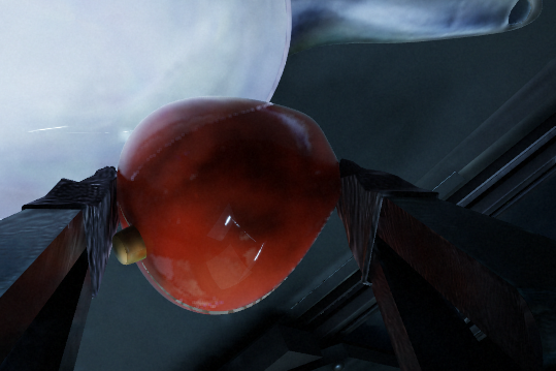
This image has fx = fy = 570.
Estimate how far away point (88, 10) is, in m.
0.172
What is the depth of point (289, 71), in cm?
22.1
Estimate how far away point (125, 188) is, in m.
0.129
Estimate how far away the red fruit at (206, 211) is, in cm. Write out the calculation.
Actual size ≈ 4.9 cm
Opposite edges: (159, 284), (276, 104)
Size in the image = √((276 − 159)² + (284 − 104)²) = 215 px
Distance from the camera = focal length × actual size ÷ size in the image = 570 × 4.9 ÷ 215 = 13.0 cm
